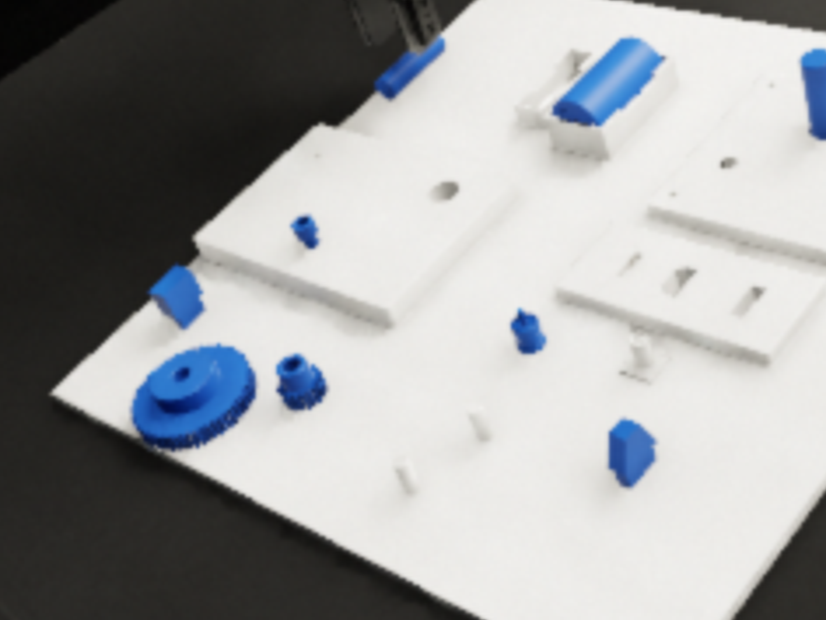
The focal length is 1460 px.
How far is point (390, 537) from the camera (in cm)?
61.5
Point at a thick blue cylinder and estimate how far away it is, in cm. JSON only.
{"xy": [593, 99], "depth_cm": 74.3}
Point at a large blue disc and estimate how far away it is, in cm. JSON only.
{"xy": [197, 387], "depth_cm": 69.1}
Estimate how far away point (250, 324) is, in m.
0.747
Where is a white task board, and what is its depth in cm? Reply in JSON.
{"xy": [796, 257], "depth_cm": 66.1}
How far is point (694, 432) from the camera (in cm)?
60.5
